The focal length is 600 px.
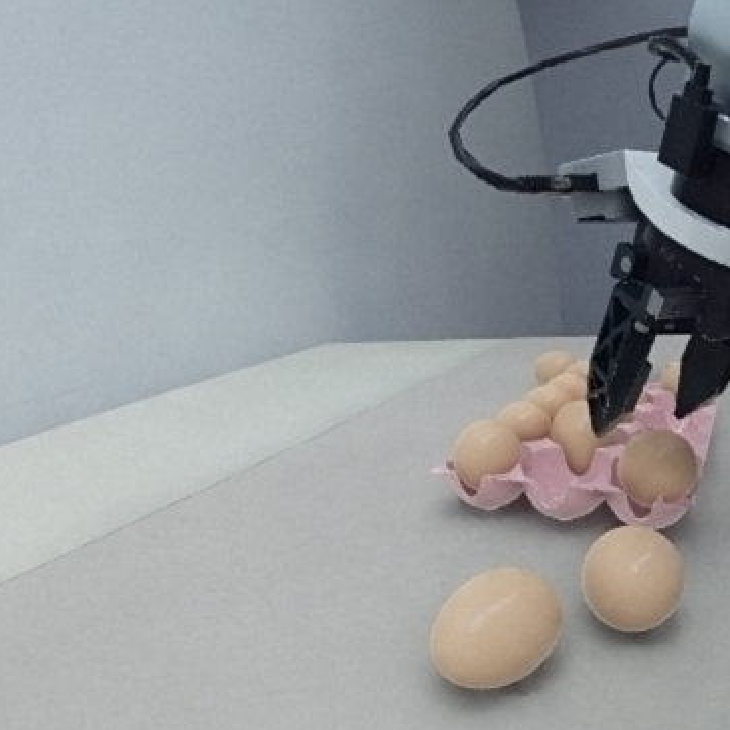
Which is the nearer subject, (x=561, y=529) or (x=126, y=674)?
(x=126, y=674)

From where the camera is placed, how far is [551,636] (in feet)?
0.576

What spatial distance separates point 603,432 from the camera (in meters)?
0.256

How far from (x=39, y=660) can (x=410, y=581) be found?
0.171 m

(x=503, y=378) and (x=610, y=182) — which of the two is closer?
(x=610, y=182)

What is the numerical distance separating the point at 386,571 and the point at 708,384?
180mm

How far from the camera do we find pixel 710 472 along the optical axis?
336 mm

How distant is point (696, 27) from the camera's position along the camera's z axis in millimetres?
164

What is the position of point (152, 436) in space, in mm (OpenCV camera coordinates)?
(-218, 73, 584)

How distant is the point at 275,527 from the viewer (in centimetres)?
33.8

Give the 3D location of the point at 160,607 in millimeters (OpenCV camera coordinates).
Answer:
(-94, 114, 252)

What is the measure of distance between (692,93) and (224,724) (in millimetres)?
263

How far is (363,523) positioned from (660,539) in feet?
0.585

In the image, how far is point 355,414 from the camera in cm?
59.6

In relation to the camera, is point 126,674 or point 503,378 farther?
point 503,378

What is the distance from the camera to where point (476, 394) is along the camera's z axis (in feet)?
2.043

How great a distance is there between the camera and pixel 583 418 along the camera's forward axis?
330mm
